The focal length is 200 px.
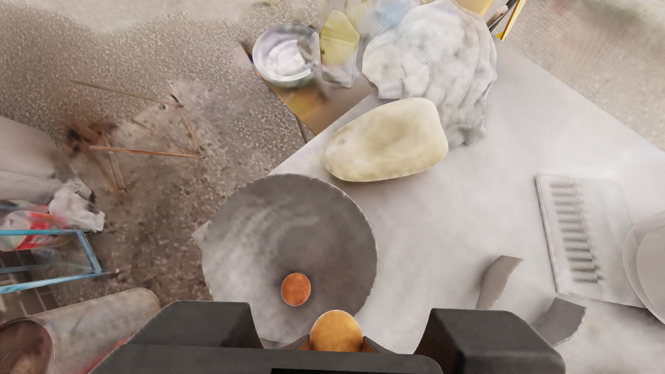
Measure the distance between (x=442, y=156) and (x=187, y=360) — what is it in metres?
0.269

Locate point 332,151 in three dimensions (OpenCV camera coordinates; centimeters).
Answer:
(0.0, -4.5, 25.1)

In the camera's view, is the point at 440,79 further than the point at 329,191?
Yes

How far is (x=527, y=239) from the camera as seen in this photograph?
26.6 centimetres

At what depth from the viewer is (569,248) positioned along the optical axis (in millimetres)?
256

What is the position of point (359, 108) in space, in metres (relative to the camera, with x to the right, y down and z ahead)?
(0.045, -0.130, 0.326)

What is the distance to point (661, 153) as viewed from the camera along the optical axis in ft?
0.943

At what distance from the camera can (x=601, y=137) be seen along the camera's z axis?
29.7 cm

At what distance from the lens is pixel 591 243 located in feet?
0.849

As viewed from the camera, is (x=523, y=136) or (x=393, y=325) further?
(x=523, y=136)

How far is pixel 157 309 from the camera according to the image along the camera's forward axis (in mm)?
972

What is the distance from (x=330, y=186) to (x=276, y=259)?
0.427ft

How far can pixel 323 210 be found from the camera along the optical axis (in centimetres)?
24.8

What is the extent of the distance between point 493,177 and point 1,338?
147.3 centimetres

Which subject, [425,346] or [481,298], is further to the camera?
[481,298]

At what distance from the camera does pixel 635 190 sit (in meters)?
0.276

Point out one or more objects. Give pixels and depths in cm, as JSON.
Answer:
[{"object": "fried ball", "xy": [291, 286], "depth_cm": 22.8}, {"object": "plastic bag", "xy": [440, 55], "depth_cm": 27.4}, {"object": "white rectangular slab", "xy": [571, 214], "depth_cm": 26.6}, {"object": "round dish", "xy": [276, 44], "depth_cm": 50.1}]

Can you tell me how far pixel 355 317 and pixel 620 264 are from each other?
1.129ft
